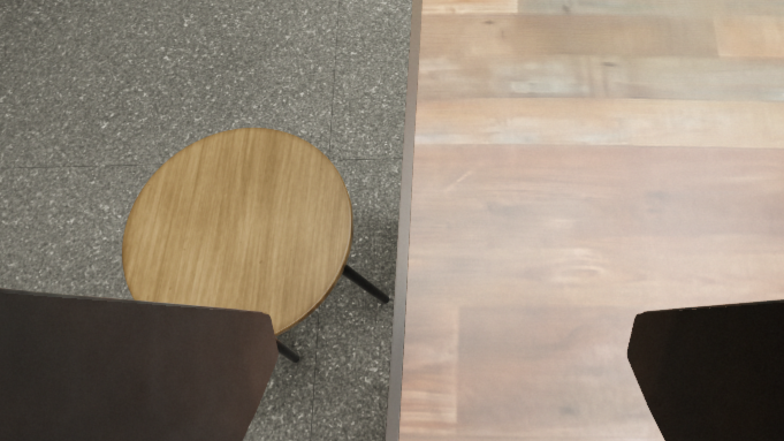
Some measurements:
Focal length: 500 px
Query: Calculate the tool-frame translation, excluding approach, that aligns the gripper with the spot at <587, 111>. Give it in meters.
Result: 0.141 m right; 0.082 m down
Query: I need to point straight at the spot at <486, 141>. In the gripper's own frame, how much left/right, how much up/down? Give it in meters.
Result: 0.037 m right; 0.105 m down
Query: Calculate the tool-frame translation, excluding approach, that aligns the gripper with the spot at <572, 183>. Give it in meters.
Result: 0.119 m right; 0.135 m down
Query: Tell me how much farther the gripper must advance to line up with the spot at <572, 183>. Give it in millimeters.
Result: 354 mm
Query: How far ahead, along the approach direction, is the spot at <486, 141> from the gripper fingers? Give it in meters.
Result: 0.389 m
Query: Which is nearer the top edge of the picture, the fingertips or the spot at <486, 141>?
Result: the spot at <486, 141>
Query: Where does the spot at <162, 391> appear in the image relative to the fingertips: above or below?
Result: below
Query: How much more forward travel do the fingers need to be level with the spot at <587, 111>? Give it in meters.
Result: 0.413 m
